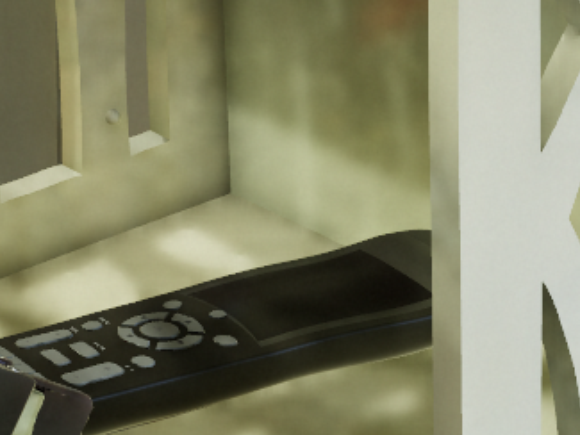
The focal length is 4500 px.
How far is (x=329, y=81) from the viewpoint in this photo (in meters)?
1.576

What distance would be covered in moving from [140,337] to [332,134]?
197mm

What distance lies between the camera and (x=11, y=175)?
264.8 centimetres

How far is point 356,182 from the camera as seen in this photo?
1582 mm

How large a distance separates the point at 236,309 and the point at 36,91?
120.2cm

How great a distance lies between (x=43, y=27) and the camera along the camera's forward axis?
2603 millimetres

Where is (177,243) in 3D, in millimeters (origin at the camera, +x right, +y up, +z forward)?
(-40, -9, 1604)

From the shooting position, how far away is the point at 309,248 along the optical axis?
159.8 cm

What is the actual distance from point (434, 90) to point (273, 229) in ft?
1.519

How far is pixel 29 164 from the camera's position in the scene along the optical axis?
2.641 metres

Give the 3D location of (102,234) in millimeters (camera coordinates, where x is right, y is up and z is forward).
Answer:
(-67, -6, 1608)

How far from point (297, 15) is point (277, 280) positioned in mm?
156

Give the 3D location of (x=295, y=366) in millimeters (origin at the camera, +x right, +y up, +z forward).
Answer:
(2, -47, 1415)

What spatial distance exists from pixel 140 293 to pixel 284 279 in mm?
125

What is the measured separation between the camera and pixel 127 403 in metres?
1.383

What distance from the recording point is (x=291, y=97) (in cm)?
159.6

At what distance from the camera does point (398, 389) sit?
149.7 cm

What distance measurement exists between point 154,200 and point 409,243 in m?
0.164

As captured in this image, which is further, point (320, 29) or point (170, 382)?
point (320, 29)
